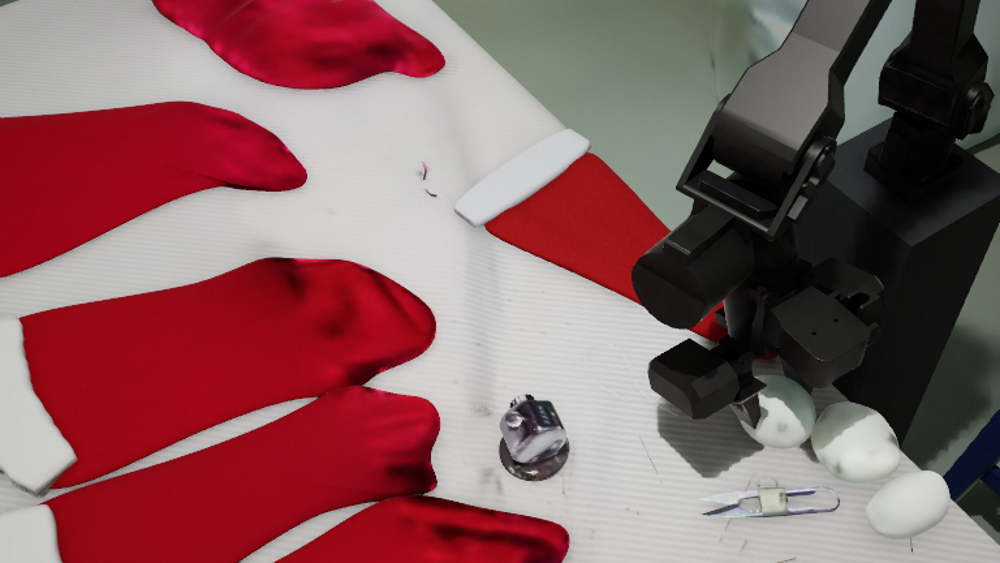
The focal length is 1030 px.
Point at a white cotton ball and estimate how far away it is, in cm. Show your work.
Position in the image: (913, 497)
Endpoints: (872, 528), (946, 483)
Apparent size = sqrt((946 - 872)**2 + (528 - 483)**2) = 87 px
Physical size ~ 6.1 cm
Distance = focal length * physical size / apparent size = 1030 * 6.1 / 87 = 72.2 cm
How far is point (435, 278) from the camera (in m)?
0.962
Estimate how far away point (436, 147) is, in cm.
108.0
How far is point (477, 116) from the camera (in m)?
1.110
